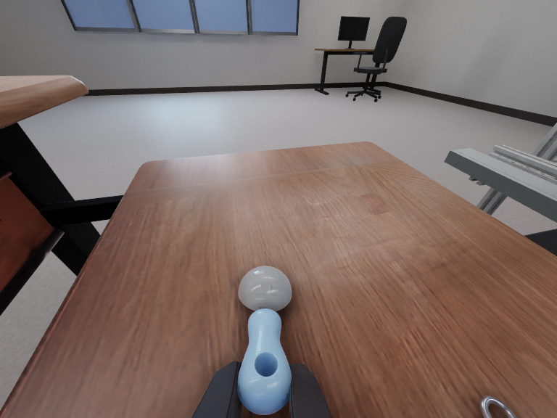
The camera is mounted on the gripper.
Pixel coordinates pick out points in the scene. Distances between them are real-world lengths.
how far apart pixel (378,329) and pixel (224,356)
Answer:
roughly 0.095 m
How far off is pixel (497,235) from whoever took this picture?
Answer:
roughly 0.198 m
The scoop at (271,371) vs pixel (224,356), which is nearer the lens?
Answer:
the scoop at (271,371)
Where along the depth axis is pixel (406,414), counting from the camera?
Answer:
roughly 0.101 m
